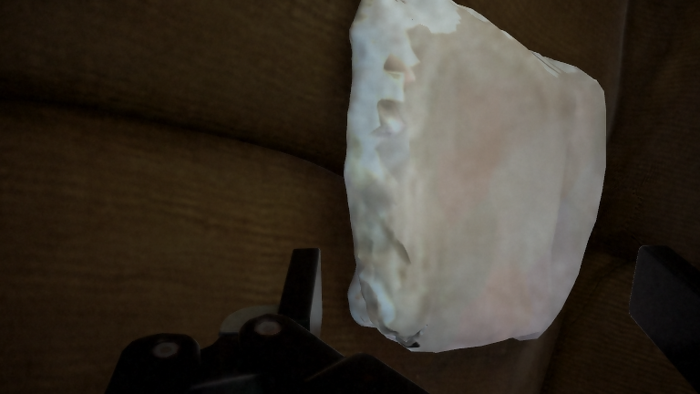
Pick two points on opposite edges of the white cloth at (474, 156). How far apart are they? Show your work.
Real span ≈ 12.5 cm
Endpoints: (467, 347), (480, 14)
Apparent span = √((480 − 467)² + (347 − 14)²) = 333 px
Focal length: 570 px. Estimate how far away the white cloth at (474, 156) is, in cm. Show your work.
Distance = focal length × real span / apparent span = 570 × 12.5 / 333 = 21.4 cm
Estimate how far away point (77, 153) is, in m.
0.165
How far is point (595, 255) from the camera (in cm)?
40.6
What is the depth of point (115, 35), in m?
0.162
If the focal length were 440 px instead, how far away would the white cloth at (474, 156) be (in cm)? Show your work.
Distance = focal length × real span / apparent span = 440 × 12.5 / 333 = 16.5 cm
